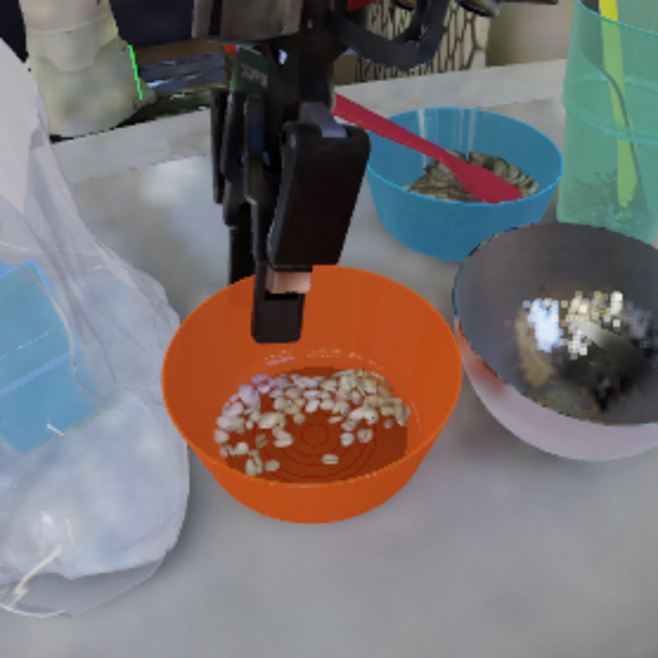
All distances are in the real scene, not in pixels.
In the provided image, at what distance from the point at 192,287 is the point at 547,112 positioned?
1.148ft

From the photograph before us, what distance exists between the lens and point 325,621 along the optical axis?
0.876 feet

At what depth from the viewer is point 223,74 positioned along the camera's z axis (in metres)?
1.083

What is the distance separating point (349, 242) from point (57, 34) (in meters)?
0.577

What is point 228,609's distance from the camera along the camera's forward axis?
0.886 ft

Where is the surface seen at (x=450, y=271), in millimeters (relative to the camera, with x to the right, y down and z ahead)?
(68, -32, 415)

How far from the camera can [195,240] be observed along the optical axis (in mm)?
444

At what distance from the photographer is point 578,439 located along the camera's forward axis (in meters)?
0.266

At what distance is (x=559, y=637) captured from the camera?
0.262 meters

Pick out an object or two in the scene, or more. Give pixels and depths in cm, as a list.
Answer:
- orange bowl (351, 327): 35.2 cm
- green cup (637, 76): 34.8 cm
- dark grey bowl (529, 332): 35.5 cm

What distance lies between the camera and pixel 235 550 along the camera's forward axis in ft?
0.947

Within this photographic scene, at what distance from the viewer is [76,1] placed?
78.7 cm

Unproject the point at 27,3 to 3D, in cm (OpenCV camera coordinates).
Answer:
(-34.8, -38.9, 78.3)
